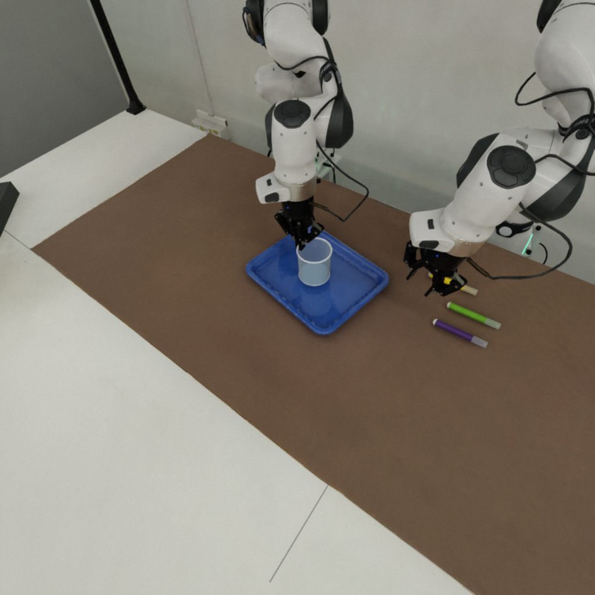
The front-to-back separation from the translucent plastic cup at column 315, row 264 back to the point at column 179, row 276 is 149 millimetres.
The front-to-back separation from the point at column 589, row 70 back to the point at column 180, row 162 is 840 millimetres.
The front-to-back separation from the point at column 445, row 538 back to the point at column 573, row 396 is 139 millimetres.
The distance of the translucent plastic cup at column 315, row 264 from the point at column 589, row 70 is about 601 millimetres.
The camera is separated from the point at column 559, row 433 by 773 millimetres.
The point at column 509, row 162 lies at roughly 543 millimetres from the camera.
